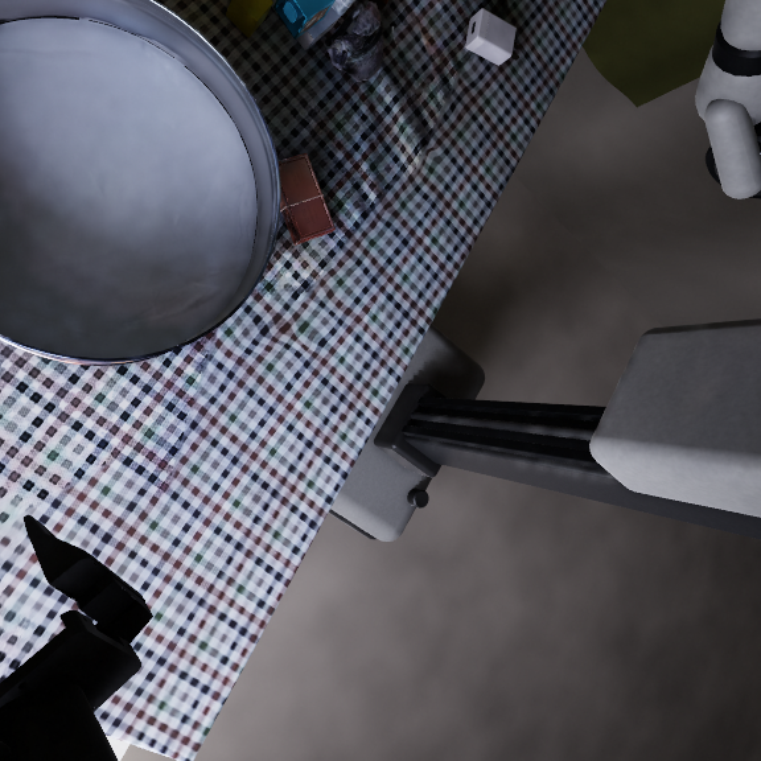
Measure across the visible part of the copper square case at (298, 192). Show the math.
Actual span ≈ 7.7 cm
Opposite edges: (285, 158), (315, 238)
Span in pixels = √((315 − 285)² + (238 − 158)²) = 85 px
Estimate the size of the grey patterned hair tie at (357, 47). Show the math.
Actual span ≈ 6.2 cm
Opposite edges: (339, 69), (380, 23)
Span in pixels = √((380 − 339)² + (69 − 23)²) = 62 px
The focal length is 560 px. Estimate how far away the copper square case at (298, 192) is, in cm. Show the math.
Distance = focal length × actual span ÷ span in pixels = 560 × 7.7 ÷ 85 = 50.7 cm
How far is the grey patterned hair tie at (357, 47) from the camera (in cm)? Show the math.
Distance = focal length × actual span ÷ span in pixels = 560 × 6.2 ÷ 62 = 56.0 cm
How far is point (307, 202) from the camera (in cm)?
51.9
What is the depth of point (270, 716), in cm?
129.9
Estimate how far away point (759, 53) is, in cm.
44.3
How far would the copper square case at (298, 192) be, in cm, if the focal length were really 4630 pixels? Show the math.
Distance = focal length × actual span ÷ span in pixels = 4630 × 7.7 ÷ 85 = 419.4 cm
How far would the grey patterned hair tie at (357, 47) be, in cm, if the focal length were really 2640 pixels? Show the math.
Distance = focal length × actual span ÷ span in pixels = 2640 × 6.2 ÷ 62 = 264.0 cm
